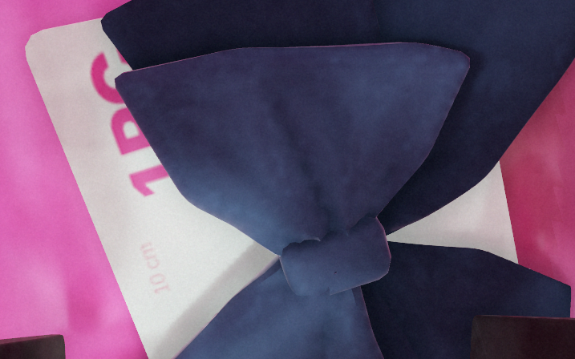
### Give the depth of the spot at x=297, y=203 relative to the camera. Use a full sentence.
The depth of the spot at x=297, y=203 is 127 millimeters.

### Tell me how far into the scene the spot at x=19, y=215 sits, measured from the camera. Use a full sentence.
The distance from the camera to the spot at x=19, y=215 is 138 millimeters.

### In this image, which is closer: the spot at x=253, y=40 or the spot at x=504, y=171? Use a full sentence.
Of the two, the spot at x=253, y=40 and the spot at x=504, y=171, the one nearest the camera is the spot at x=253, y=40.

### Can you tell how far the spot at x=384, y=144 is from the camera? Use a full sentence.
From where the picture was taken, the spot at x=384, y=144 is about 126 millimeters away.

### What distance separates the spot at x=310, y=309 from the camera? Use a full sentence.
The photo places the spot at x=310, y=309 at a depth of 133 millimeters.

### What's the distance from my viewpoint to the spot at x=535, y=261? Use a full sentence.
In this image, the depth of the spot at x=535, y=261 is roughly 158 millimeters.

